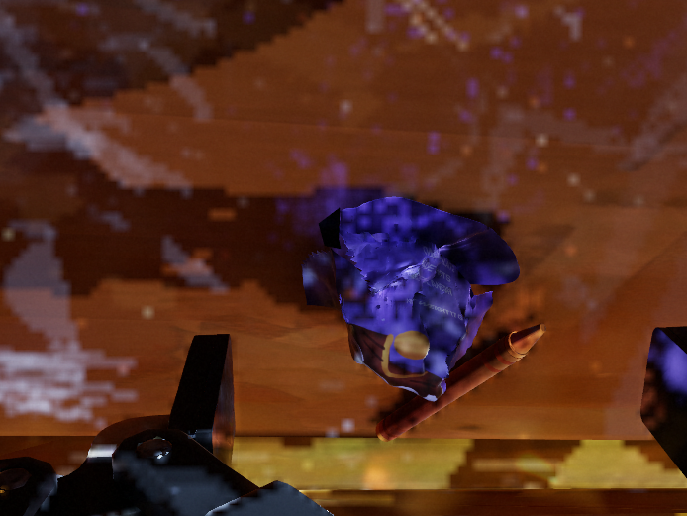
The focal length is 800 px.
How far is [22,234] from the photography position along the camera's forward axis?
180 millimetres

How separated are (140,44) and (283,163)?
0.040m

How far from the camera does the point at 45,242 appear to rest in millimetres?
183

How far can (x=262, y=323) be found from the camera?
0.223m

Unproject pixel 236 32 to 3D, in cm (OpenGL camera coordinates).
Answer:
(-1.8, 3.7, -13.3)

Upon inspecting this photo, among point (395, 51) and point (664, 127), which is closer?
point (395, 51)

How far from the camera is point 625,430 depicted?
31.9cm

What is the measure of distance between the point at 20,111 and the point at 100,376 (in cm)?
12.3

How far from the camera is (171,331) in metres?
0.225

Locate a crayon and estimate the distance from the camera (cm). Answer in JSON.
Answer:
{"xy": [515, 344], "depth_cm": 23.0}

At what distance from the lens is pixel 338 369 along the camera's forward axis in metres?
0.254

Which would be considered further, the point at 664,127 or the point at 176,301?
the point at 176,301

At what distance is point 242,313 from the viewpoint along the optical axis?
21.8 centimetres

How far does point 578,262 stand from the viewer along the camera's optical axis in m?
0.203

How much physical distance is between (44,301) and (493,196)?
0.117 m

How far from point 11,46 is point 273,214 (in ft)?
0.214

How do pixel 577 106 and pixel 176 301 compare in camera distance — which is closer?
pixel 577 106

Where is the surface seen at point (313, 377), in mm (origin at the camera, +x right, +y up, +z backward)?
(-10, -39, -258)
